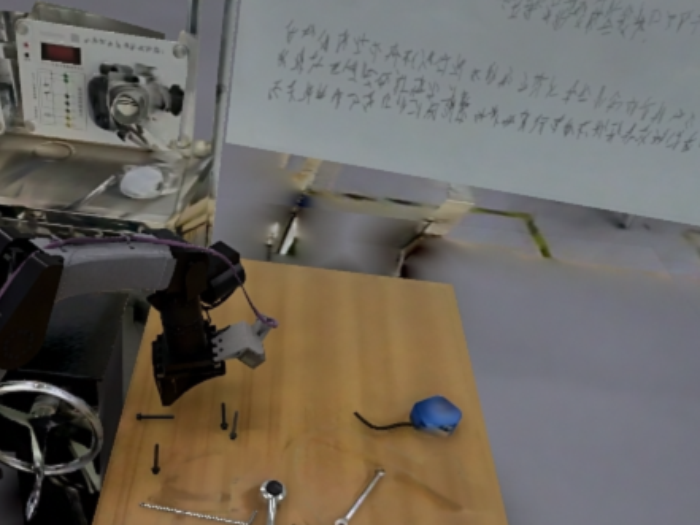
| the chrome handwheel located at [35, 419] distance to camera | 43.0 inches. |
| sensor-to-blue faceted block located at [426, 416] distance | 48.2 inches. |
| camera range to the surface at [208, 270] | 40.9 inches. |
